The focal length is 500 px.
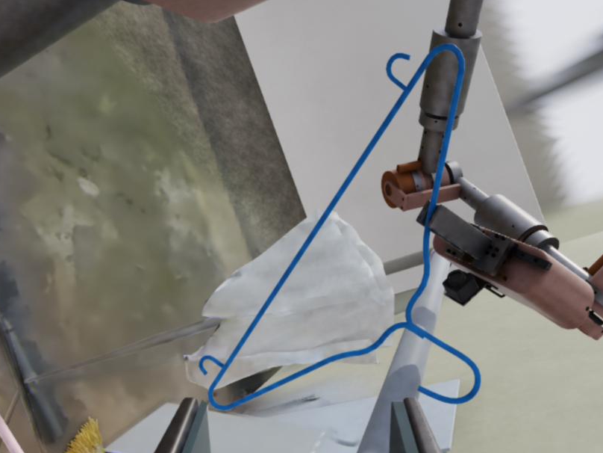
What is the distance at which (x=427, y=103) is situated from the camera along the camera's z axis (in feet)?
2.354

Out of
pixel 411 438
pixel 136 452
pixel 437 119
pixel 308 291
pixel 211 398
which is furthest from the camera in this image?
pixel 136 452

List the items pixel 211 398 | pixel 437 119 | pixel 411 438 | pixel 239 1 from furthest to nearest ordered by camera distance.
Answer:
pixel 437 119 > pixel 211 398 > pixel 239 1 > pixel 411 438

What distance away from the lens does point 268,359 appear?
3.931 feet

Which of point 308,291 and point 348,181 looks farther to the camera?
point 308,291

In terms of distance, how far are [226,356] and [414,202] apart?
73.0cm

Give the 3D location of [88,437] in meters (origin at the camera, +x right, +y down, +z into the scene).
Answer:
(-0.761, 0.755, 1.794)

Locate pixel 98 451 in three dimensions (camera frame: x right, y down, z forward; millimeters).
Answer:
(-713, 789, 1761)

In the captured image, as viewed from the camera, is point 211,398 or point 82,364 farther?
point 82,364

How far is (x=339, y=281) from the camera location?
1049mm

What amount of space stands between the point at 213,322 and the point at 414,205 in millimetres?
796

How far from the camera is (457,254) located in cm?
49.4

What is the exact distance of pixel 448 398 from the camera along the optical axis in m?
0.468

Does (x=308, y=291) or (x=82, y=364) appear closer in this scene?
(x=308, y=291)

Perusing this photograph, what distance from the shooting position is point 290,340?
1.208 meters

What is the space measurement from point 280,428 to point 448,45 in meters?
1.848

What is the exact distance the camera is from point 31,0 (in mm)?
337

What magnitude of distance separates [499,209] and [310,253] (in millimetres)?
459

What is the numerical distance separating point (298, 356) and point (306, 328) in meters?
0.069

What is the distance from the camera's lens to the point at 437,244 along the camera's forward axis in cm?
54.0

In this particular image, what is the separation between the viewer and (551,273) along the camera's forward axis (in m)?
0.428

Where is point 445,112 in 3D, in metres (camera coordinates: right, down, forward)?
(0.209, -0.164, 0.711)

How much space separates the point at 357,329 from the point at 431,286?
1.134 ft
